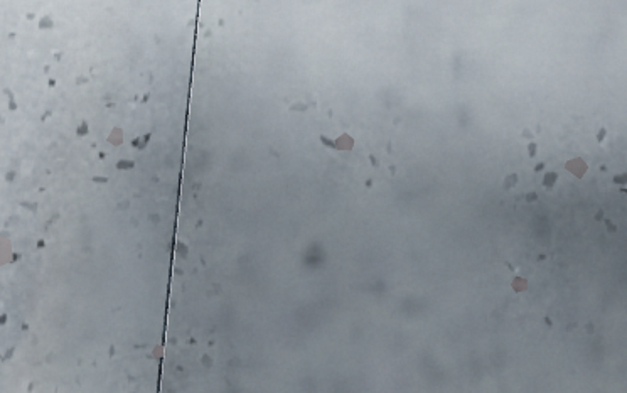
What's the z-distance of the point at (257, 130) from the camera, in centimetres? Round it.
Approximately 18 centimetres
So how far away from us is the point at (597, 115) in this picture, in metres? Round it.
Approximately 0.18 metres
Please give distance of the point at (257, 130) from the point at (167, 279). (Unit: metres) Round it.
Approximately 0.02 metres
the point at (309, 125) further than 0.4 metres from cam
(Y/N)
N
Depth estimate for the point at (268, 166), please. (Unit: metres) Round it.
Approximately 0.18 metres
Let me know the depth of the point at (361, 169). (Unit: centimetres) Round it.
Approximately 18 centimetres
